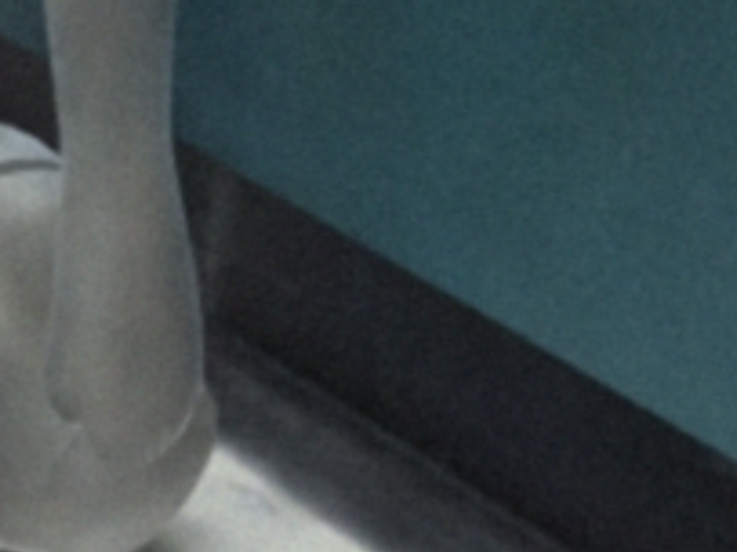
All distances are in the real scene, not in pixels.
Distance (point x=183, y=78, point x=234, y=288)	59mm
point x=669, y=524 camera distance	241mm
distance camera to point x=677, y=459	237mm
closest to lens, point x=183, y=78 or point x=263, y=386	point x=183, y=78
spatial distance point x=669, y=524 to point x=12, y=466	85mm
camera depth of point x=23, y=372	180mm
